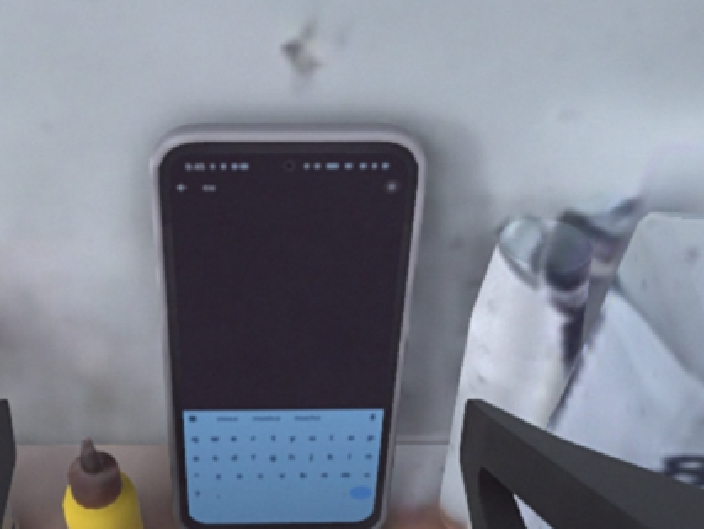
How much is the distance from the smartphone at 282,229 to point 630,408, in mm? Just the number.
=> 113
What's the camera's distance to point 561,319, in mm? Just the number.
=> 281
Which of point 504,339 and point 410,401 is at the front, depth-wise?
=> point 504,339
Work out how far the smartphone at 282,229 is from the camera's viewpoint. Answer in mm. Just the number.
=> 274
Of point 630,408 and point 576,403, which is a longer way from the camera?
=> point 576,403
Let me know whether point 300,98 is farther from the camera than 510 mm.
=> No
